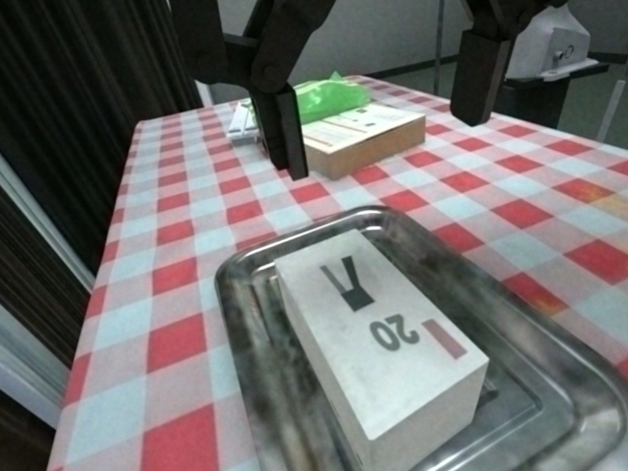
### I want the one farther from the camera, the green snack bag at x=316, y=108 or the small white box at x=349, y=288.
the green snack bag

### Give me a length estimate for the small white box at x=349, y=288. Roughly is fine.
around 13 centimetres

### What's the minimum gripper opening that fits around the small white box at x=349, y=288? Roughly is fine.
around 8 centimetres

